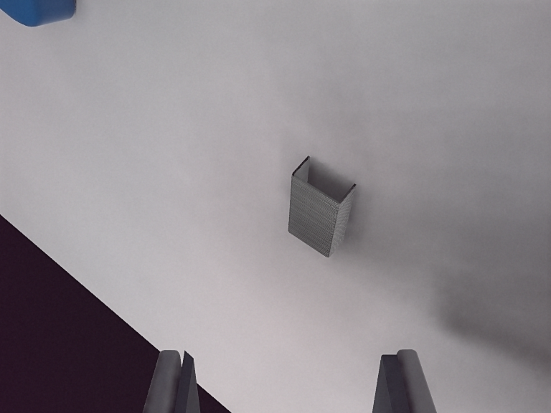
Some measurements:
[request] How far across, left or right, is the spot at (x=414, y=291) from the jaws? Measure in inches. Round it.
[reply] Right: 1 in
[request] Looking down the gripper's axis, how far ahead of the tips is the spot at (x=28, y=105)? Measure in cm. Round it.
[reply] About 12 cm
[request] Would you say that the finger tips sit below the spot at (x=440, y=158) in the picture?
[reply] Yes
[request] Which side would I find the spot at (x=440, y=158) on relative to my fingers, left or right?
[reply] Right
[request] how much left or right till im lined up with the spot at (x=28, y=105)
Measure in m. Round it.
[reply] Left: 0.10 m
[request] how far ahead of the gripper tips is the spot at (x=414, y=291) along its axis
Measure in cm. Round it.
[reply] About 2 cm
